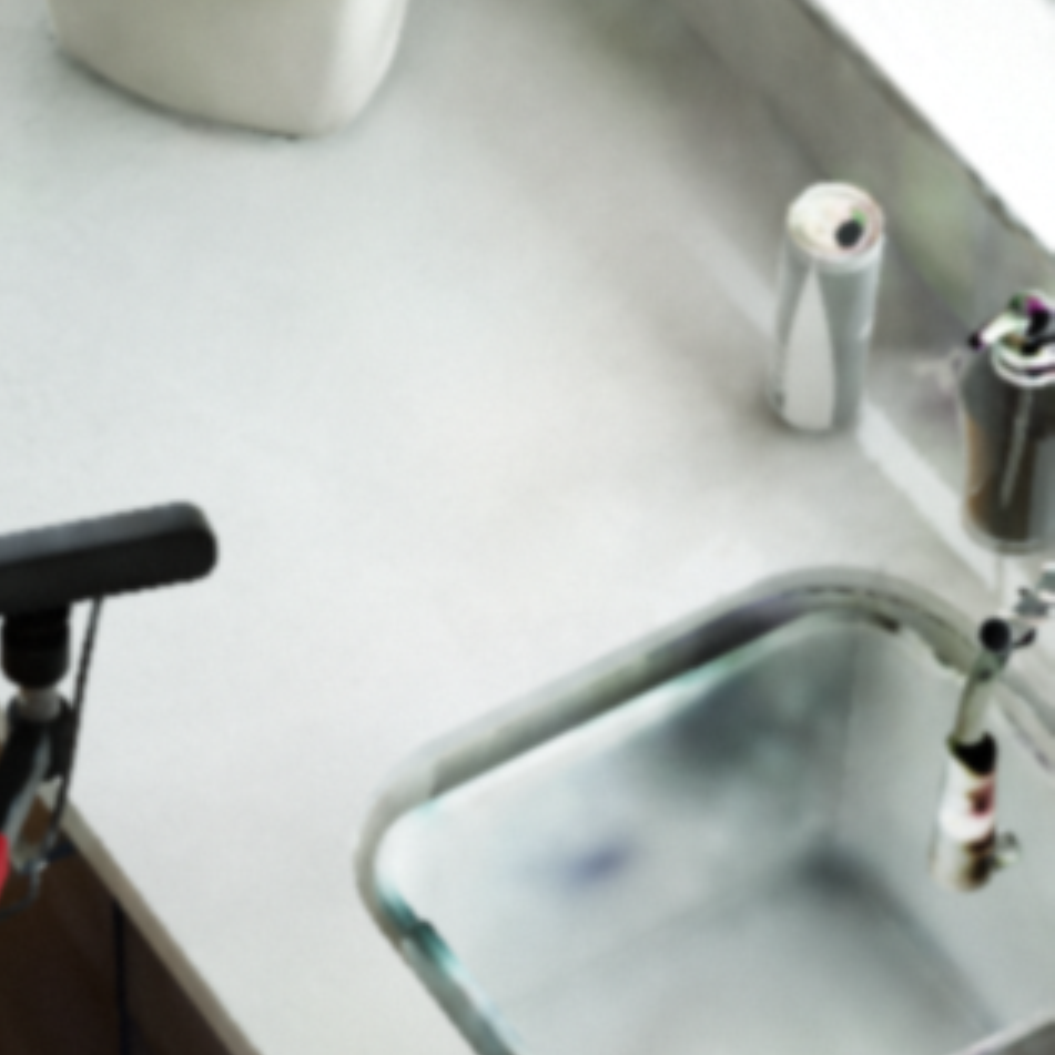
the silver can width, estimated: 6 centimetres
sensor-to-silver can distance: 374 centimetres
